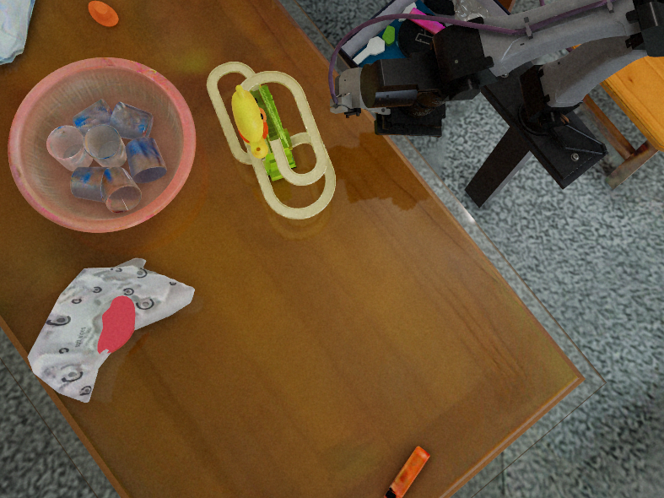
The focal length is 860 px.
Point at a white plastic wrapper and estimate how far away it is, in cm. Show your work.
Position in the image: (82, 336)
Endpoints: (40, 378), (152, 271)
Size in pixels = √((152 − 40)² + (378 − 271)²) = 155 px
True size ≈ 20.6 cm
Distance from the camera = focal length × true size / size in pixels = 860 × 20.6 / 155 = 114.3 cm
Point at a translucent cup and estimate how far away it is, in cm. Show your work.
Position in the image: (119, 188)
Endpoints: (108, 168), (129, 210)
Size in pixels = √((129 − 108)² + (210 − 168)²) = 47 px
True size ≈ 6.8 cm
Distance from the camera = focal length × true size / size in pixels = 860 × 6.8 / 47 = 124.4 cm
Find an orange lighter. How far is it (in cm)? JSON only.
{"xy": [411, 471], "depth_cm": 123.2}
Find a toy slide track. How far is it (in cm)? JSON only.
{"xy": [271, 159], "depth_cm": 126.4}
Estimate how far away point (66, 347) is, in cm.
119.0
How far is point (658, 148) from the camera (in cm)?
164.8
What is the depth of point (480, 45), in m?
1.03
